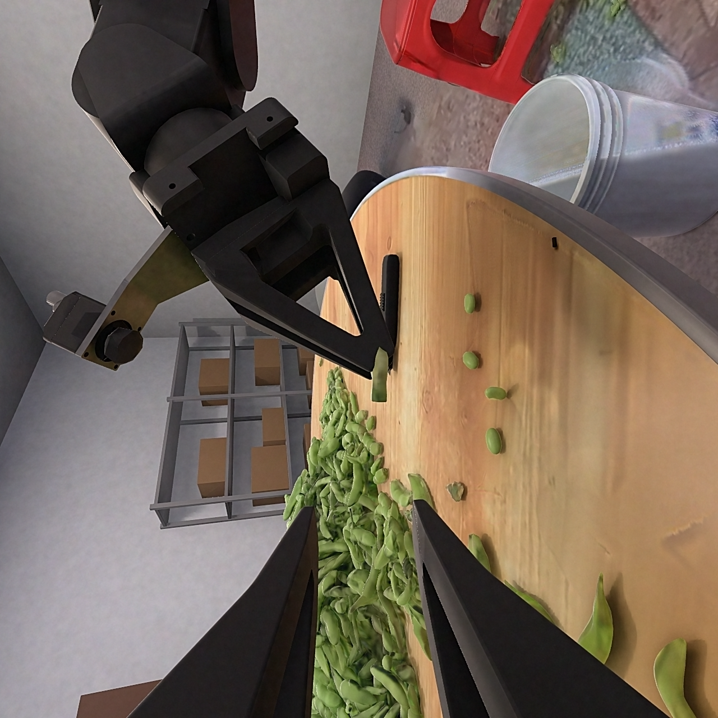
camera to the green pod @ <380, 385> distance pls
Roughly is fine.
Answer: That's 17 centimetres.
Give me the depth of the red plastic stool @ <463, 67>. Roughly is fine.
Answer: The depth is 123 centimetres.
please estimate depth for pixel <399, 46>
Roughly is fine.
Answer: 118 centimetres.
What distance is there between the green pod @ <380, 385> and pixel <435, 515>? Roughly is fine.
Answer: That's roughly 8 centimetres.
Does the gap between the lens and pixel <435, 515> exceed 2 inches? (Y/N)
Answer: Y
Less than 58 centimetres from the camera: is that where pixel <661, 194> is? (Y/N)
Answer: N
